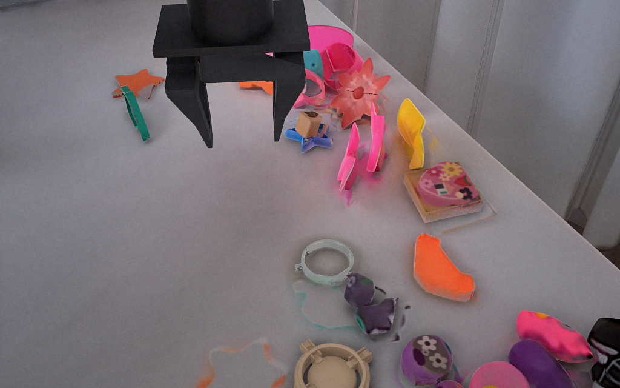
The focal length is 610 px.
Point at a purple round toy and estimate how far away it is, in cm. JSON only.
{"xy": [418, 355], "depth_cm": 41.3}
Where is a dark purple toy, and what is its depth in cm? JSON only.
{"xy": [376, 316], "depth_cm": 43.3}
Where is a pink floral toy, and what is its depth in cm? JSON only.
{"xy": [440, 197], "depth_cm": 52.7}
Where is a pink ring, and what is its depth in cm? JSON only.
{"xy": [307, 100], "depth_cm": 64.8}
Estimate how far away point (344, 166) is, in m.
0.552
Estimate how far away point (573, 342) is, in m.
0.407
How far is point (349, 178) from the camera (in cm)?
54.9
